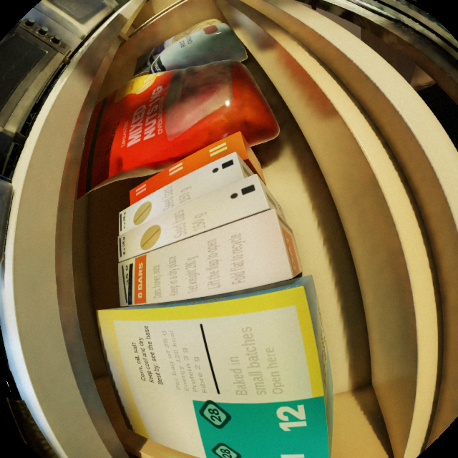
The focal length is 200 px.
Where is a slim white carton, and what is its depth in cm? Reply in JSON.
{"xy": [233, 196], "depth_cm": 14.3}
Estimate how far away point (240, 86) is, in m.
0.188
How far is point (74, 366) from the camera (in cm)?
11.3
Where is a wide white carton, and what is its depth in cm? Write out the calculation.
Location: (242, 248)
Edges: (198, 234), (213, 295)
Apparent size = sqrt((213 - 198)^2 + (295 - 234)^2) = 63 px
Real size: about 4.6 cm
Depth = focal length * real size / apparent size = 200 * 4.6 / 63 = 14.6 cm
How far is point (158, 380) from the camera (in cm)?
11.1
